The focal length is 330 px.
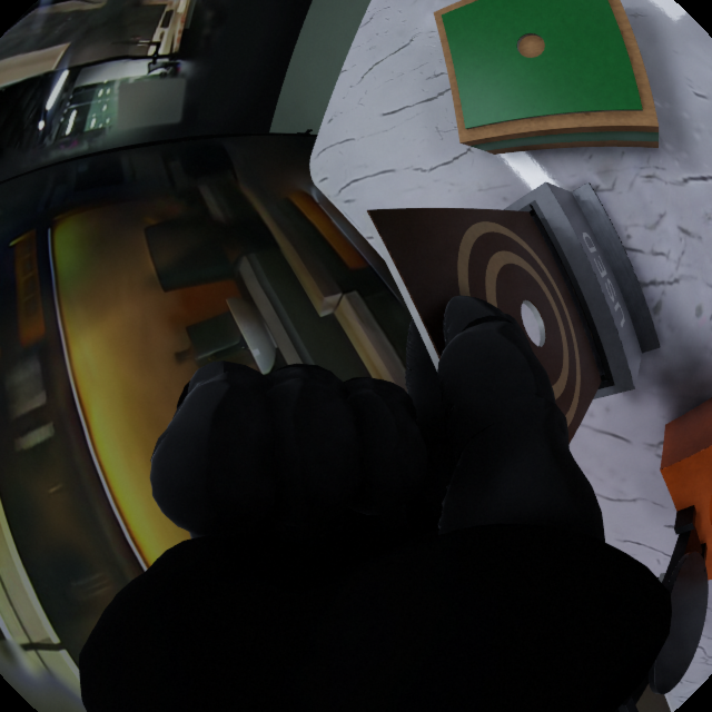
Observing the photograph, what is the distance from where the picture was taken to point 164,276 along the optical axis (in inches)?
19.69

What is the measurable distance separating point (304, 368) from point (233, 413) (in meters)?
0.027

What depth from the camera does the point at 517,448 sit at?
0.047m

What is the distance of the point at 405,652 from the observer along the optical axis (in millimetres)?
18

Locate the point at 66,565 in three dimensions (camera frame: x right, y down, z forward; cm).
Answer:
(-38.5, 27.9, 25.0)

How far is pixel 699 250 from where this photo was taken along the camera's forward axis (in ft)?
0.510

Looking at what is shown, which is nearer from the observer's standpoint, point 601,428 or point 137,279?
point 601,428

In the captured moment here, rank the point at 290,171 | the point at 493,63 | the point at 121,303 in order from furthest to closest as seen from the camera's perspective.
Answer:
the point at 290,171 > the point at 121,303 > the point at 493,63

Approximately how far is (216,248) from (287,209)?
21.5cm

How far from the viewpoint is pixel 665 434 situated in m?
0.203

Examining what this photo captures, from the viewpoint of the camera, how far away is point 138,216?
0.524 m

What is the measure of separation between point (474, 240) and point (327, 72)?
1794 mm

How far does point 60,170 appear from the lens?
18.59 inches

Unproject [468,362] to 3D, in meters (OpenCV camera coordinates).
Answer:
(0.025, 0.001, 0.070)

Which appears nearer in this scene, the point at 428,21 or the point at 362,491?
the point at 362,491

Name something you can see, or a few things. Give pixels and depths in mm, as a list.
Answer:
- carton [648, 129]: 122 mm

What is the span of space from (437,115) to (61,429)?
641mm

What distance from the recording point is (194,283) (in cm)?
52.1
